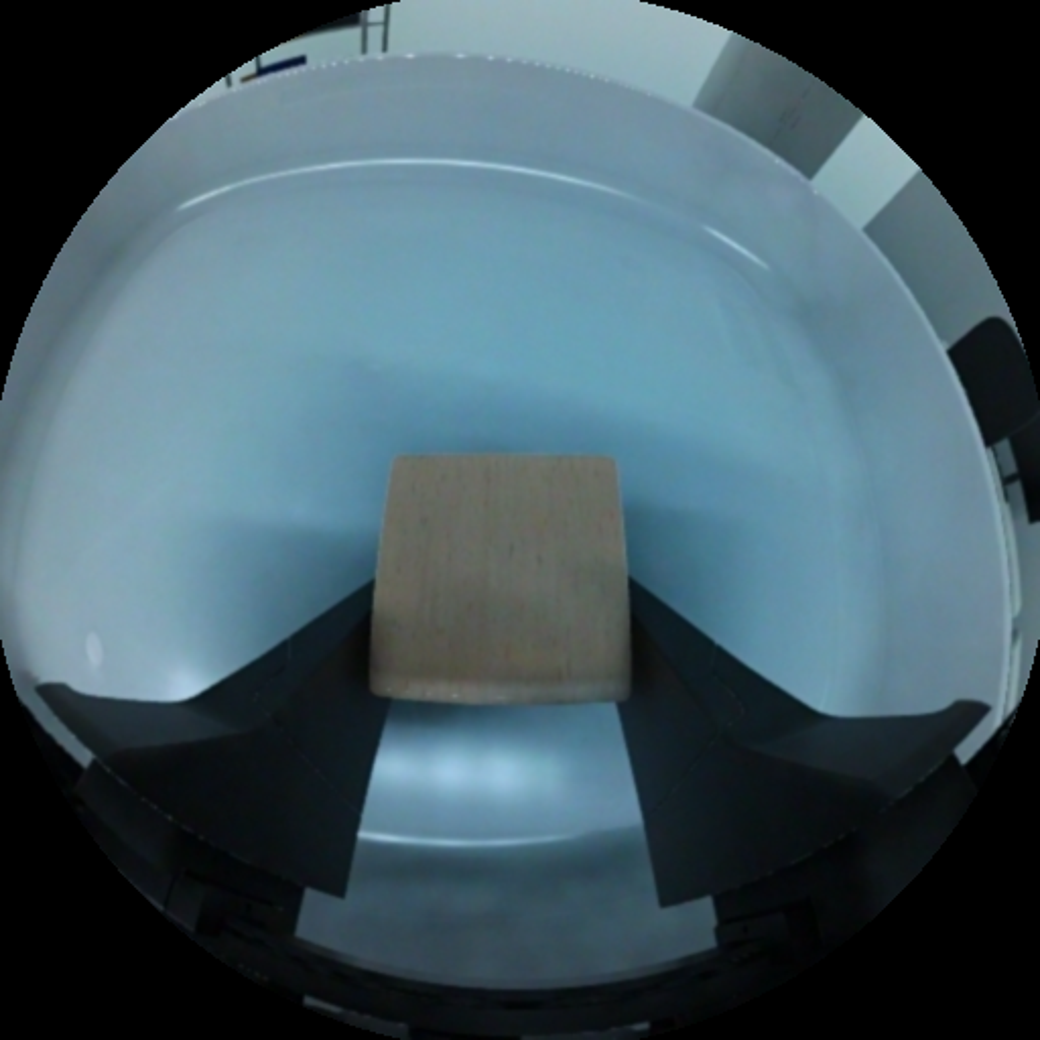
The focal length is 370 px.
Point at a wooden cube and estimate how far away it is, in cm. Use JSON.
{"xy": [453, 620], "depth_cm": 5.8}
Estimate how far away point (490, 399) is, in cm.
13.6
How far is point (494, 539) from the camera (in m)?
0.063
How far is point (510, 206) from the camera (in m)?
0.176
